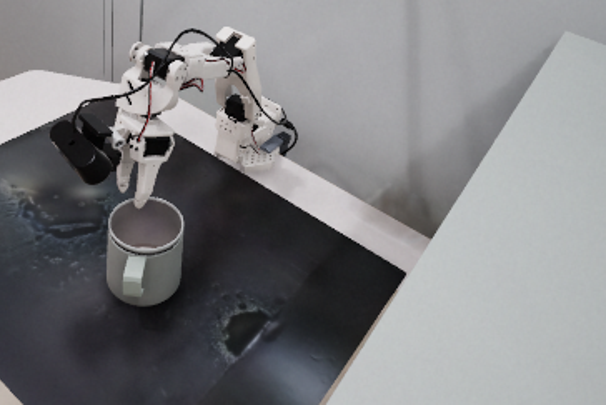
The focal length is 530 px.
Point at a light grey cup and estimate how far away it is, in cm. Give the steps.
Pixel: (158, 257)
Edge pixels: (106, 251), (181, 251)
Size in the image = 181 − 106 = 75 px
Real size ≈ 8.6 cm
Distance from the camera = focal length × real size / size in the image = 530 × 8.6 / 75 = 60.8 cm
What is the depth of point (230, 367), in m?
0.59
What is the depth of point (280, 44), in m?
0.92
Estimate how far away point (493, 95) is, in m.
0.73
